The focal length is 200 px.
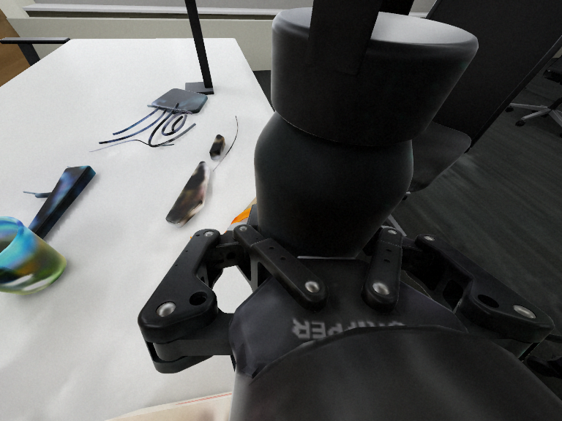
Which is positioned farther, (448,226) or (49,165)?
(448,226)

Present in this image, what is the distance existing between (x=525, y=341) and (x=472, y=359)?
6.8 cm

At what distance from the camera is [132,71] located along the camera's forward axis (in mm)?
701

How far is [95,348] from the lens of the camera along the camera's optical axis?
20.7 centimetres

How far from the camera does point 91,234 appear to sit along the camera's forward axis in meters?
0.29

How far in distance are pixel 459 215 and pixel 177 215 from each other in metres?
1.73

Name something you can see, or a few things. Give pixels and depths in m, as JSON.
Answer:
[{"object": "small black block", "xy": [214, 154], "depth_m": 0.397}]

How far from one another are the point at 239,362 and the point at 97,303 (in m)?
0.28

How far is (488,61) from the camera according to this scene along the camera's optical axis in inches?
30.70

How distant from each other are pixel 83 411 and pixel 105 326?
0.07 meters

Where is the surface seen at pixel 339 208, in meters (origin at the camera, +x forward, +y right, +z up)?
(0.072, 0.021, 0.001)

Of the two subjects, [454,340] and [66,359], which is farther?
[66,359]

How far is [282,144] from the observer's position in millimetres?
74

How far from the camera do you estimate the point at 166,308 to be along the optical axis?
0.06 metres

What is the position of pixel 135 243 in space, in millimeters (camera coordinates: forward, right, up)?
(285, -212, -47)

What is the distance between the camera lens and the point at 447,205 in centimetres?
138.7

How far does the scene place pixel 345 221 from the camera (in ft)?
0.25

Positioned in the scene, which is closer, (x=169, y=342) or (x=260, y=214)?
(x=169, y=342)
